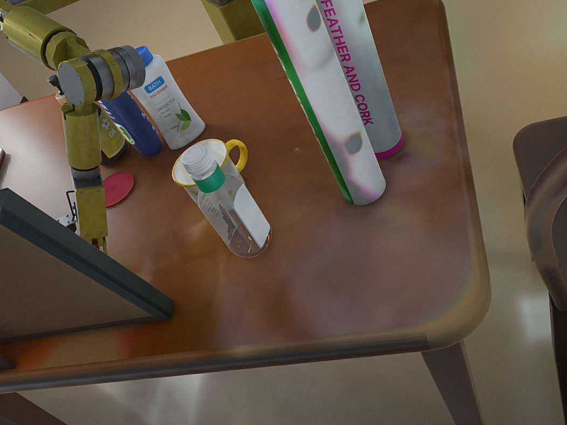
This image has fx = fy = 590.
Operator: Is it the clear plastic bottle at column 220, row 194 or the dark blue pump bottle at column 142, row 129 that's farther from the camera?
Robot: the dark blue pump bottle
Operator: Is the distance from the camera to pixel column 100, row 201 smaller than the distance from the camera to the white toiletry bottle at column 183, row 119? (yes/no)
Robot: yes
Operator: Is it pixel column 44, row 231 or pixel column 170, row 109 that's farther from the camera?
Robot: pixel column 170, row 109
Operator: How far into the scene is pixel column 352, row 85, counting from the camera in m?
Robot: 0.839 m
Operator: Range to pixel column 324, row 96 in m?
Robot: 0.741 m
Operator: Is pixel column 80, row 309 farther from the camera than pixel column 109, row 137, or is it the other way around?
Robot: pixel column 109, row 137
